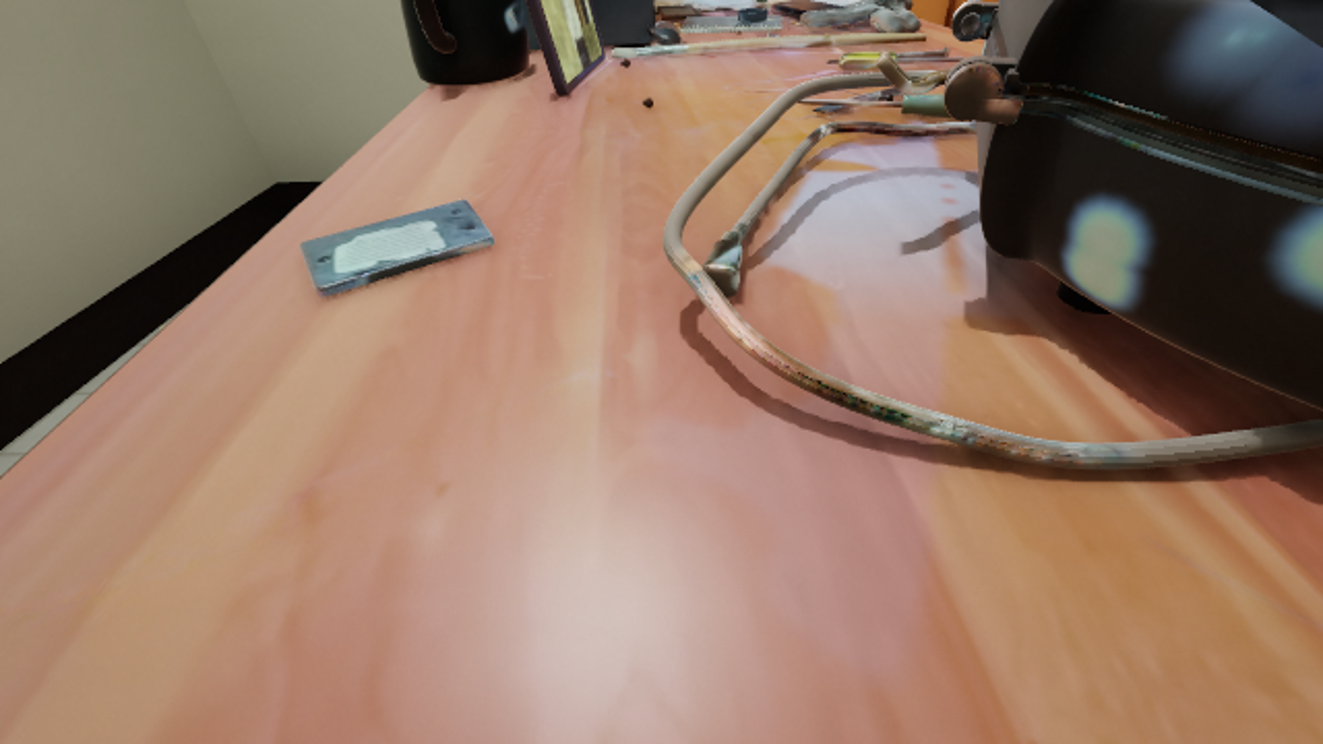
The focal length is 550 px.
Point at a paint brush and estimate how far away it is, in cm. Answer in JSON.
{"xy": [803, 38], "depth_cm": 59.0}
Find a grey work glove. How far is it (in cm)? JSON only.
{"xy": [885, 11], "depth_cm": 64.6}
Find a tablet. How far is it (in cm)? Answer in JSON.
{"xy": [577, 21], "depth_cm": 51.8}
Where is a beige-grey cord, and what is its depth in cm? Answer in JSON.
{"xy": [724, 261], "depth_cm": 22.2}
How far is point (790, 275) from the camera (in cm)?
23.8
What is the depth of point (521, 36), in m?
0.537
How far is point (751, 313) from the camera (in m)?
0.218
